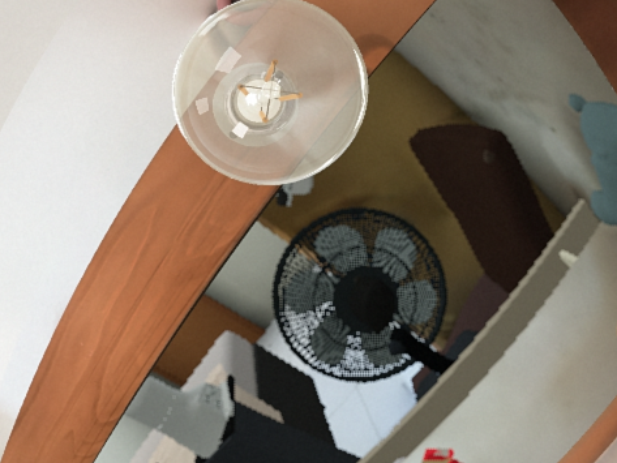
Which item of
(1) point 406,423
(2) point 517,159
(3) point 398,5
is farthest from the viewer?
(1) point 406,423

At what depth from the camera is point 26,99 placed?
33.9 centimetres

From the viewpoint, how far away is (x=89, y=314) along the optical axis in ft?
0.916

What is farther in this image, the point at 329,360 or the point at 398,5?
the point at 329,360

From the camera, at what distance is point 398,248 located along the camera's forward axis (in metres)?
0.306

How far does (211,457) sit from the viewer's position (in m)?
0.327

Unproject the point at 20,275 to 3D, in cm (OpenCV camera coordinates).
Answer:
(-29.3, 3.6, 37.7)

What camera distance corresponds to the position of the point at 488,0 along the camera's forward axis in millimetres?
270

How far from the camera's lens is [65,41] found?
1.088 feet

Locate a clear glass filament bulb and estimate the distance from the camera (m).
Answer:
(290, 86), 0.110 m

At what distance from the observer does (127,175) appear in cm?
36.8

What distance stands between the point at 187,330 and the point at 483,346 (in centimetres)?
24.1

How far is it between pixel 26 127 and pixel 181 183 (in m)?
0.211

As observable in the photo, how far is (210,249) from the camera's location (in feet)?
0.928

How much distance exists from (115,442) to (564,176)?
1.417 ft

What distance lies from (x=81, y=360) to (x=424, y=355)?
26.9 centimetres

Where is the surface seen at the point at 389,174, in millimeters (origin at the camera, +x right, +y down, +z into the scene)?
(54, -39, 292)

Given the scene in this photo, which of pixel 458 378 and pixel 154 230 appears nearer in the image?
pixel 154 230
